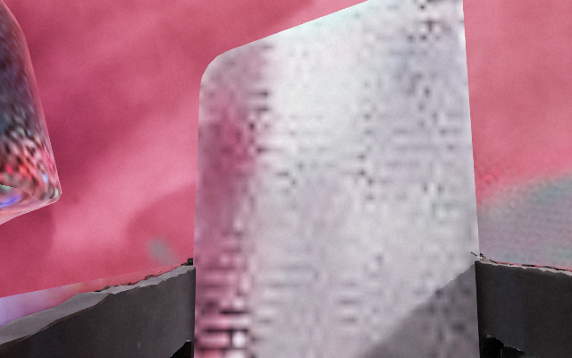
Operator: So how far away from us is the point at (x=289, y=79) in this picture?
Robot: Approximately 6.7 cm.
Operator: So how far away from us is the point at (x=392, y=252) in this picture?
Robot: Approximately 6.4 cm.
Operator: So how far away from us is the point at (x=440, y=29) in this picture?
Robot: Approximately 6.8 cm.
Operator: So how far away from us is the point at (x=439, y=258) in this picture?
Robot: Approximately 6.4 cm.
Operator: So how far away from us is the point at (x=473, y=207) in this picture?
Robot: Approximately 6.5 cm.
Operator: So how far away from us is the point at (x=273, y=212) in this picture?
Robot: Approximately 6.5 cm.
